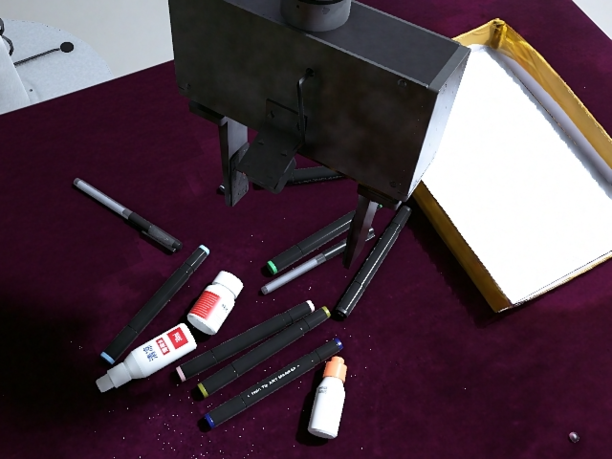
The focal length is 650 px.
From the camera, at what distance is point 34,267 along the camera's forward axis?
0.663 metres

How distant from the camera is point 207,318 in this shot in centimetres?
62.2

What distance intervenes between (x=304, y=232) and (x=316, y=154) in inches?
12.89

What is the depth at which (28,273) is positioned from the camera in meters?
0.659

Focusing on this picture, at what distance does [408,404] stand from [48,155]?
0.474 m

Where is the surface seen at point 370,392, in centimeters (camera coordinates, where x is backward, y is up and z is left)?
(-63.7, -16.1, -6.4)

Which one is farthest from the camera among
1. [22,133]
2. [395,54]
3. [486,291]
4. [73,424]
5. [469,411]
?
[22,133]

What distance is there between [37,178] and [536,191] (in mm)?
570

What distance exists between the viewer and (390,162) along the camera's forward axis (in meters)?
0.358

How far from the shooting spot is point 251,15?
340mm

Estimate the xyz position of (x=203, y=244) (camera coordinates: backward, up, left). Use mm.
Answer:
(-692, -16, 110)

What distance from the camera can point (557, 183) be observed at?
771 mm

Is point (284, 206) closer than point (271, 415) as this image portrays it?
No

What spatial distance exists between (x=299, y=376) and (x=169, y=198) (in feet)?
0.795

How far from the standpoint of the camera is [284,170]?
0.376 meters

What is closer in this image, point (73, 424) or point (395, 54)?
point (395, 54)

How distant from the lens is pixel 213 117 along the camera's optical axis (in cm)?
42.0
